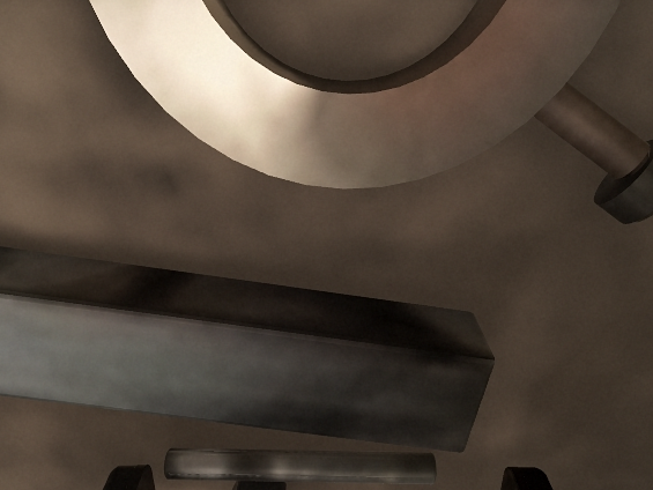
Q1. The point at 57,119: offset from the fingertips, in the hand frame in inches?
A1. 1.7 inches left, 2.8 inches up and 0.2 inches forward

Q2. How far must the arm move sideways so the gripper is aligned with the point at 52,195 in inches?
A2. 1.9 inches left

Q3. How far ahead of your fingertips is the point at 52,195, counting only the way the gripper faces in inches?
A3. about 0.2 inches

